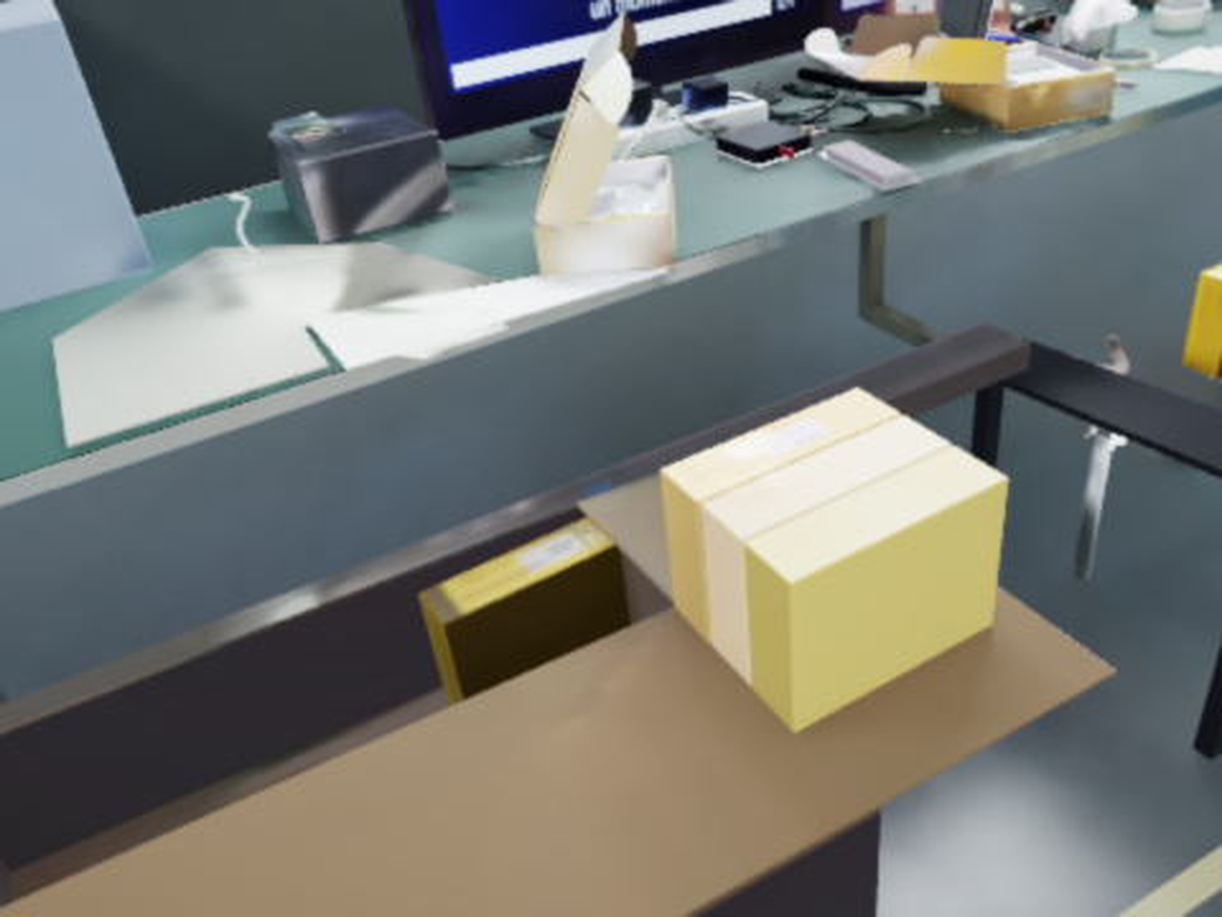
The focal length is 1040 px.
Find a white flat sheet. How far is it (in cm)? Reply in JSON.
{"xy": [225, 301], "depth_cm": 129.9}
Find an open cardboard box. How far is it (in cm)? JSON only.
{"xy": [996, 100], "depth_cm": 150.7}
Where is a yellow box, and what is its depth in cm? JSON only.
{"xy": [887, 576], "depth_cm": 85.0}
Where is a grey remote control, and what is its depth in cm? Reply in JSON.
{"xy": [892, 174], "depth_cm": 136.3}
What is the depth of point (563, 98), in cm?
161.3
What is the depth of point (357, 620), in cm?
113.3
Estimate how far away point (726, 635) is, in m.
0.941
